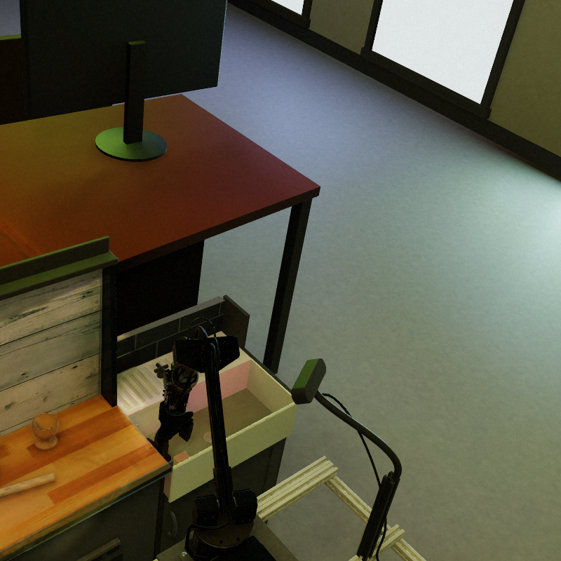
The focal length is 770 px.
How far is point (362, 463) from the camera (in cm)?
231.2
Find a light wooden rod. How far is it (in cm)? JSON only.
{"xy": [6, 491], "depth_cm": 138.0}
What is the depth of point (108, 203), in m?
1.916
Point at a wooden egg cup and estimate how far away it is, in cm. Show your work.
Position in the image: (50, 426)
Opposite edges: (45, 412), (45, 449)
Apparent size = 449 - 412 = 37 px
Real size ~ 7.2 cm
Distance from the camera = focal length * real size / apparent size = 770 * 7.2 / 37 = 149.8 cm
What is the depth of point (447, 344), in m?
2.854
